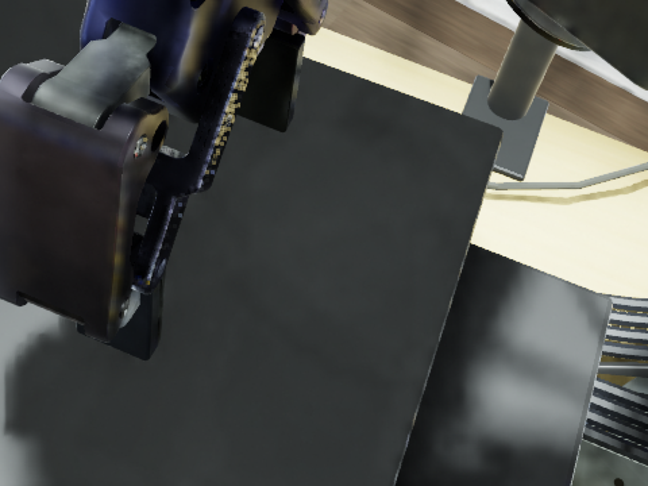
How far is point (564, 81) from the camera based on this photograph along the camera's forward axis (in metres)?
2.18

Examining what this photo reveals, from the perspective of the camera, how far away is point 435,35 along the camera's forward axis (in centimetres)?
220.5

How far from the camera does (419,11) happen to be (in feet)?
7.34

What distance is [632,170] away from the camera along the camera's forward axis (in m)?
0.57

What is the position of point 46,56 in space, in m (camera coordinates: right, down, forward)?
(-0.113, -0.076, 0.427)

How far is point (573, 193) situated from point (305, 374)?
294 millimetres

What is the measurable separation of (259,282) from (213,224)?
30 millimetres

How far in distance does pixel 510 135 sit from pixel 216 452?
336 mm

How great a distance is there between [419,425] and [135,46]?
0.739 ft

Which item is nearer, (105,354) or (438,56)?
(105,354)

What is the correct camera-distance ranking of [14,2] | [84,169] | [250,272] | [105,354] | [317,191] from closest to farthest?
[84,169] → [105,354] → [250,272] → [317,191] → [14,2]

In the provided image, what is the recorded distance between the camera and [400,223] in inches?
16.01

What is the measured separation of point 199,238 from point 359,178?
2.78 inches

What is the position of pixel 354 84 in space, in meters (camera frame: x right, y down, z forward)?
(0.013, -0.068, 0.444)

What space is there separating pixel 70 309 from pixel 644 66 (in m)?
0.13

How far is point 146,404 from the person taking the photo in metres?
0.35

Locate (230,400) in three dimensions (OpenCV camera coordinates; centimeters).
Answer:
(-3.2, 5.3, 35.4)

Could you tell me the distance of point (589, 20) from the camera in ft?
0.47

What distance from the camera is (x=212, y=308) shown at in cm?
37.3

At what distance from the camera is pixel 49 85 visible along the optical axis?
190mm

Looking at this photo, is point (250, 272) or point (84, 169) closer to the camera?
point (84, 169)

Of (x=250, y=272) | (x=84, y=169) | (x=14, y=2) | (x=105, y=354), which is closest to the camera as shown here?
(x=84, y=169)

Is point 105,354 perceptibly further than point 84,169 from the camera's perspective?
Yes
